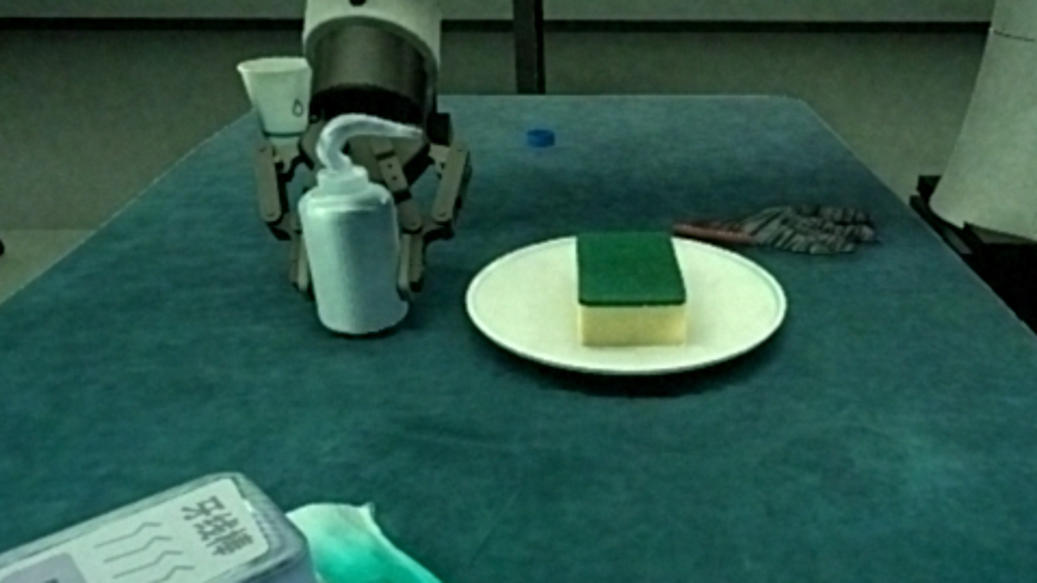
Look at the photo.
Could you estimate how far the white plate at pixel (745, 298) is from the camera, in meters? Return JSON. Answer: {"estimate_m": 0.556}
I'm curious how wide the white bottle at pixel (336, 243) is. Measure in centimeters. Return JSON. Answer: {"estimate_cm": 5.2}
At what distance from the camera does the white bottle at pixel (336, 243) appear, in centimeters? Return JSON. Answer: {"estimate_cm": 48.6}
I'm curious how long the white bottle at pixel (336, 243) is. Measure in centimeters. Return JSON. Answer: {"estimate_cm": 8.2}
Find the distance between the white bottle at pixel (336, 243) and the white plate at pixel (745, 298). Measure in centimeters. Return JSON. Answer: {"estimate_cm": 25.7}
